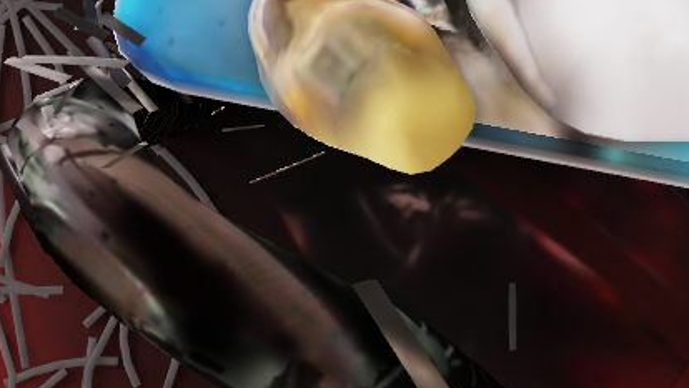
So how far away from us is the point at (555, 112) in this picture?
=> 790 millimeters
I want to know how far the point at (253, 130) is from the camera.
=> 1353 millimeters
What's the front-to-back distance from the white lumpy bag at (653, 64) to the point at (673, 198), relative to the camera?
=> 541 millimeters
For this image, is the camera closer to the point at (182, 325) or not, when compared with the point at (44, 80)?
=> Yes
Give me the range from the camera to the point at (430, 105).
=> 769 millimeters
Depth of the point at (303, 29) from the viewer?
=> 802 millimeters
